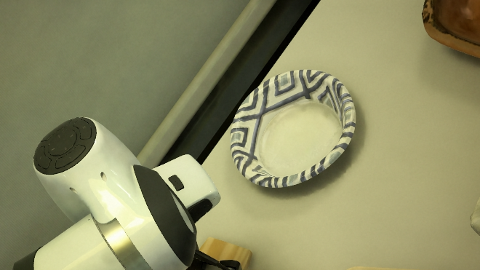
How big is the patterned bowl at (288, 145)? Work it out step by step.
Actual size ≈ 14.8 cm
Opposite edges: (232, 157), (351, 97)
Size in pixels = √((351 − 232)² + (157 − 97)²) = 133 px
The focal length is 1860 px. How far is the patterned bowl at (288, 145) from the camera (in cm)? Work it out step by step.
Distance = focal length × actual size / size in pixels = 1860 × 14.8 / 133 = 207.0 cm
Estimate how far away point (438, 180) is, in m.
2.002
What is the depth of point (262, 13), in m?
2.256
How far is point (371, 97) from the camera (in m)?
2.095
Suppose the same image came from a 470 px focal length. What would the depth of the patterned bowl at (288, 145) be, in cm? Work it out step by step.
Distance = focal length × actual size / size in pixels = 470 × 14.8 / 133 = 52.3 cm
